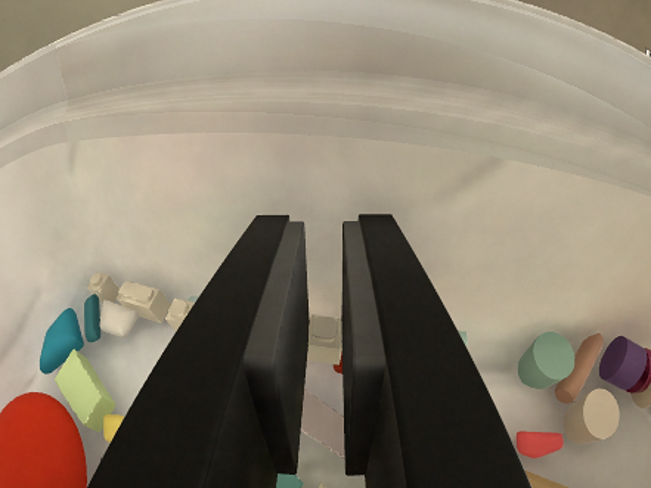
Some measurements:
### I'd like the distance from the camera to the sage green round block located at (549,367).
70 millimetres

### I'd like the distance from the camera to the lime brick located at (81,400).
64 millimetres

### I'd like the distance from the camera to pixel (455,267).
68 millimetres

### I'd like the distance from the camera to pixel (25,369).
78 millimetres

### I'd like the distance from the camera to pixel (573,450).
59 millimetres

